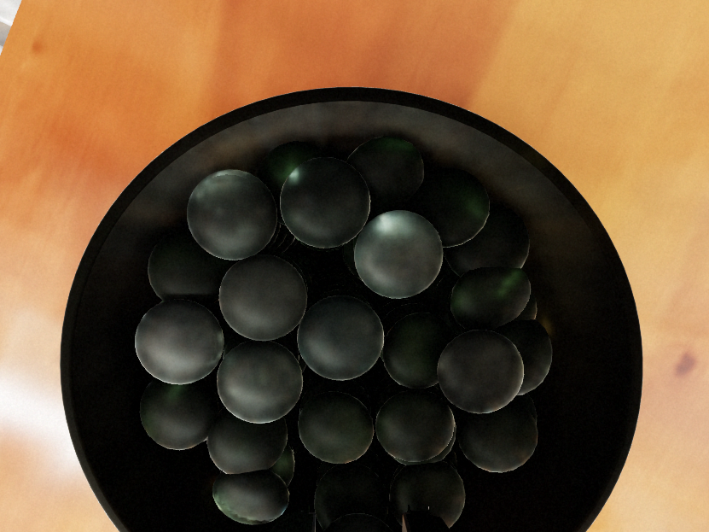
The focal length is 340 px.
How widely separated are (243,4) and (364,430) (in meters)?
0.14

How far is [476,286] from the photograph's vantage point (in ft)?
0.28

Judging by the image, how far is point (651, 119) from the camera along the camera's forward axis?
13.5 centimetres

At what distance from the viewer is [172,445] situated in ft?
0.29

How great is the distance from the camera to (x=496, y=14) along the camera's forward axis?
12.3cm

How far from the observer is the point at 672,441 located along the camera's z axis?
15.9 cm

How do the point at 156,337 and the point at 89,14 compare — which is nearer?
the point at 156,337

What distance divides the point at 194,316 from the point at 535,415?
0.09m

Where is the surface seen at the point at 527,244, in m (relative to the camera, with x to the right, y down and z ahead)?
(0.042, -0.006, 0.088)

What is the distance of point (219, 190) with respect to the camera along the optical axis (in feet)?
0.24

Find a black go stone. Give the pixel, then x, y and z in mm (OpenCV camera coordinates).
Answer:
(248,300), at (-24, 8, 77)

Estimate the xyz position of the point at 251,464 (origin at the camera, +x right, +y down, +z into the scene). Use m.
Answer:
(-0.027, 0.050, 0.090)

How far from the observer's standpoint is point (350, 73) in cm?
12.2

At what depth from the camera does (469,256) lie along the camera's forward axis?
8.7 centimetres

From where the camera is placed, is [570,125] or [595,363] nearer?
[595,363]

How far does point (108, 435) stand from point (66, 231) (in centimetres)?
8.5

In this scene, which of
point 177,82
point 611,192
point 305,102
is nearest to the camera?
point 305,102

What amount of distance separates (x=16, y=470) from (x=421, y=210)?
190mm
